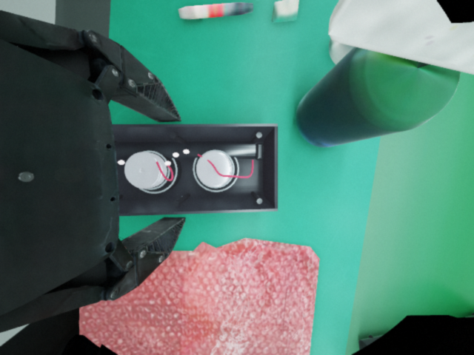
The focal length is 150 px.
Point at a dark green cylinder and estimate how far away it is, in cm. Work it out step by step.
Position in the image: (359, 86)
Edge pixels: (368, 50), (386, 135)
Apparent span = √((386 - 368)² + (135 - 50)²) = 87 px
Physical span ≈ 6.8 cm
Depth = focal length · physical span / apparent span = 150 · 6.8 / 87 = 11.7 cm
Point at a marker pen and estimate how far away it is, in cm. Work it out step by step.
Position in the image: (223, 9)
Edge pixels: (201, 11), (253, 7)
Apparent span = √((253 - 201)² + (11 - 7)²) = 52 px
Physical span ≈ 6.8 cm
Depth = focal length · physical span / apparent span = 150 · 6.8 / 52 = 19.6 cm
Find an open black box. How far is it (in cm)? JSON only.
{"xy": [244, 165], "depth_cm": 21.2}
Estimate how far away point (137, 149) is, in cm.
18.4
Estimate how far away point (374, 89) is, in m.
0.11
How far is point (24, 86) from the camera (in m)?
0.04
